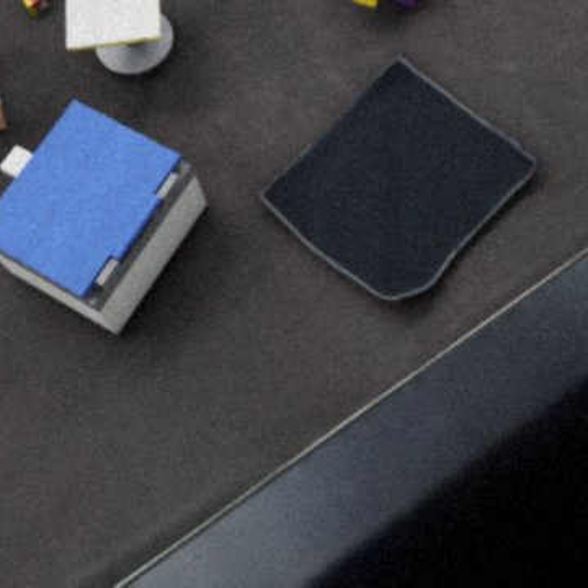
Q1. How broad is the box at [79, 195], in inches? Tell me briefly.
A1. Best guess: 7.9 in.

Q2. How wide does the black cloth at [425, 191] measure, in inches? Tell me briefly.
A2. 9.7 in or so.

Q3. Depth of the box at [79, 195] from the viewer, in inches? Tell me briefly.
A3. Somewhere near 42.5 in.

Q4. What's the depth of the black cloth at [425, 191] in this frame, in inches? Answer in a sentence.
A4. Its depth is about 45.6 in.

